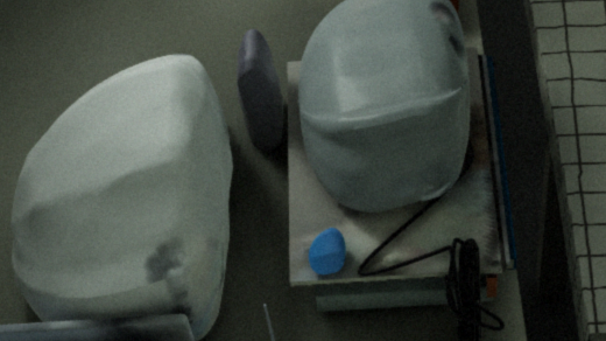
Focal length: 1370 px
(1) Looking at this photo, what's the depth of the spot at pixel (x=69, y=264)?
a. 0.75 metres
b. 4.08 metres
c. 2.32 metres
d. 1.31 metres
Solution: d
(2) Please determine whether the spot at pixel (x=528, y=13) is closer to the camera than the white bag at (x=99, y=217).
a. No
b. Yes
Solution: a
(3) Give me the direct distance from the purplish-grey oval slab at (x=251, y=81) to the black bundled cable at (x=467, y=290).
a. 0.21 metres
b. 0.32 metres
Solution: b
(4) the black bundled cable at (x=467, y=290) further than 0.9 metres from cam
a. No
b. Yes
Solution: b
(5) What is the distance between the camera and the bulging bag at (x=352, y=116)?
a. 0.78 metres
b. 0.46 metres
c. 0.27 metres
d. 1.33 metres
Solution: d
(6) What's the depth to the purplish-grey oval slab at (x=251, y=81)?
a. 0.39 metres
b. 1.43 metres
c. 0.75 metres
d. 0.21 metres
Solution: b
